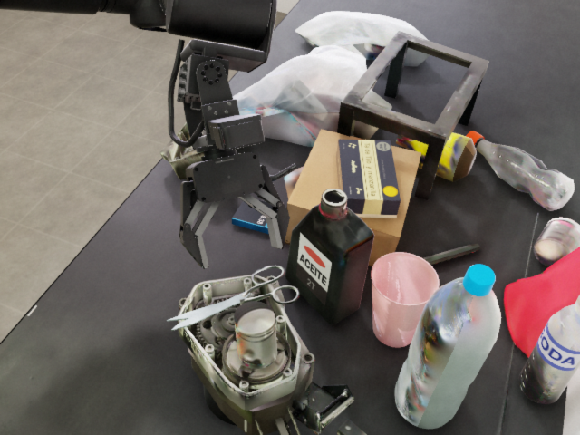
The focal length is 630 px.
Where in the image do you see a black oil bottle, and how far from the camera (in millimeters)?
(345, 248), 848 millimeters

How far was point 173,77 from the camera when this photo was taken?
2.476ft

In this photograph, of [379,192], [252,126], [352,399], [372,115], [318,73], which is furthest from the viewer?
[318,73]

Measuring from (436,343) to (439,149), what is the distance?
0.480m

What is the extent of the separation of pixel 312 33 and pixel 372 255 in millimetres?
708

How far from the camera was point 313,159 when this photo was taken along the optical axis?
3.681ft

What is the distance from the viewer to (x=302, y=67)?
121.2cm

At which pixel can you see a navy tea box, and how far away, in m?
[363, 167], 1.052 m

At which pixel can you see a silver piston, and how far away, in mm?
[248, 336], 714 mm

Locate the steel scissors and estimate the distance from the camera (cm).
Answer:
(190,321), 78.6 cm

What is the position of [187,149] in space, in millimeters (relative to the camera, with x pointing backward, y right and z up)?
(-1219, -200, 133)

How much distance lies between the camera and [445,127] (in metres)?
1.099

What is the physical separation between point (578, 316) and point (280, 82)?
699 millimetres

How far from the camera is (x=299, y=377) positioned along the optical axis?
2.546ft

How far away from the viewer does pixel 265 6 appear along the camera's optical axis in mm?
705

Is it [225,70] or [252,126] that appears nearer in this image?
[252,126]

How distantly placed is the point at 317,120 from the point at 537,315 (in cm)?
52.9

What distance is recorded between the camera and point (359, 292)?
3.126 feet

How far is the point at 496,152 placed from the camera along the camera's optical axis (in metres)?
1.218

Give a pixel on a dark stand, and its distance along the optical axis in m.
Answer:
(373, 116), 1.122 m

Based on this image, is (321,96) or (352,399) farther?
(321,96)

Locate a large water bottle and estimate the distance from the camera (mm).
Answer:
(462, 345), 690 mm

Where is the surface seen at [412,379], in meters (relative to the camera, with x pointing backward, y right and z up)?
(-0.794, 0.156, -0.205)
